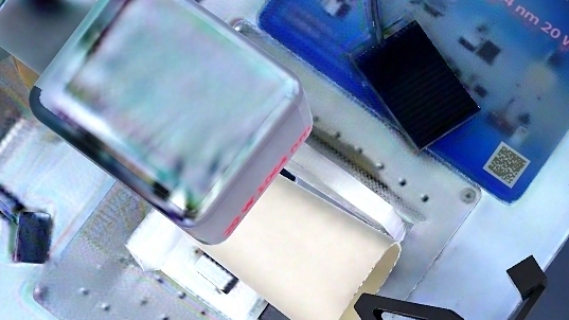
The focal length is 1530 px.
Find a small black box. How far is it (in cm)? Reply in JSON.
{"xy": [415, 73], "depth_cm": 135.5}
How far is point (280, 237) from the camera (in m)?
1.252
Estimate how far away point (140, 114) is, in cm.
83.3
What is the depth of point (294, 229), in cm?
125.2
